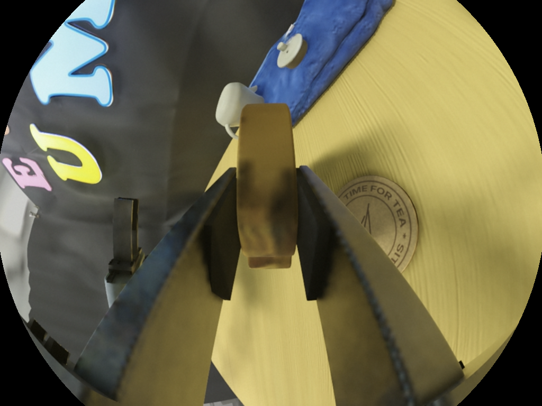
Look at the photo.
I want the one farther from the camera, the spot at 381,241 or the white teapot lid located at 289,57.
=> The white teapot lid located at 289,57
distance from camera to the brown toast slice located at 259,243?
=> 77 millimetres
What is the depth value of the spot at 261,183?
=> 72 millimetres
Along the viewing direction, how far away is the spot at 184,276?
=> 30 millimetres
Give me the range from the camera to the spot at 262,104.
=> 90 millimetres
Please give distance of the spot at 184,276 from the brown toast slice located at 259,243.
=> 48 millimetres
